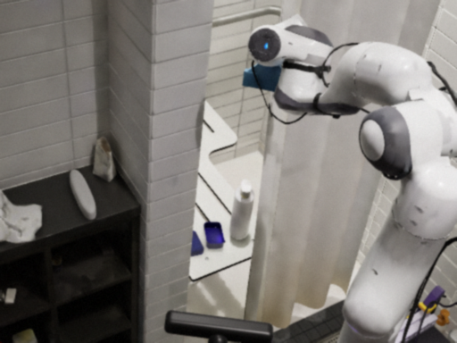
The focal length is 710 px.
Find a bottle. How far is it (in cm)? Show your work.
Pixel: (240, 225)
Edges: (232, 211), (251, 214)
Span in the image = √((251 − 232)² + (214 − 211)²) = 19 px
Physical span ≈ 6.6 cm
Distance from the camera = focal length × physical span / span in the image = 710 × 6.6 / 19 = 246.6 cm
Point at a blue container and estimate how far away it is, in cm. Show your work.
Pixel: (217, 242)
Edges: (204, 236), (223, 233)
Span in the image = √((223 − 204)² + (236 − 233)²) = 19 px
Physical span ≈ 6.5 cm
Distance from the camera = focal length × physical span / span in the image = 710 × 6.5 / 19 = 242.9 cm
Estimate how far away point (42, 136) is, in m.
1.901
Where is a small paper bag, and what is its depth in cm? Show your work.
Pixel: (103, 164)
Edges: (96, 140), (106, 180)
Span in the image = √((106 − 96)² + (180 − 140)²) = 41 px
Physical span ≈ 11.7 cm
Distance from the camera = focal length × physical span / span in the image = 710 × 11.7 / 41 = 202.6 cm
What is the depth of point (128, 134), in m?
1.879
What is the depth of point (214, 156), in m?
3.438
